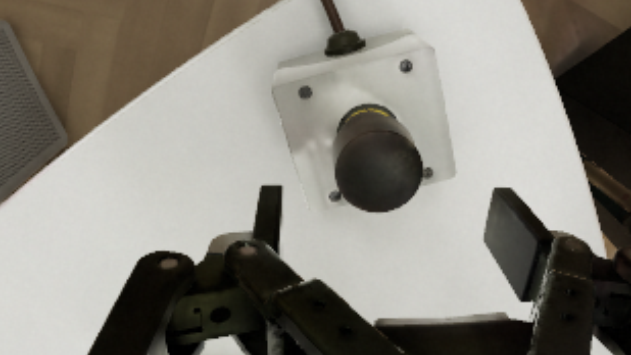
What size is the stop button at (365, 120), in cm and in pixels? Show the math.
True size: about 7.9 cm
Endpoints: (288, 145), (443, 96)
Apparent size = sqrt((443 - 288)^2 + (145 - 96)^2) = 163 px
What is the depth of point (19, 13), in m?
0.95
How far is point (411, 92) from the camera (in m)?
0.22
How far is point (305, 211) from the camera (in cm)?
31.8
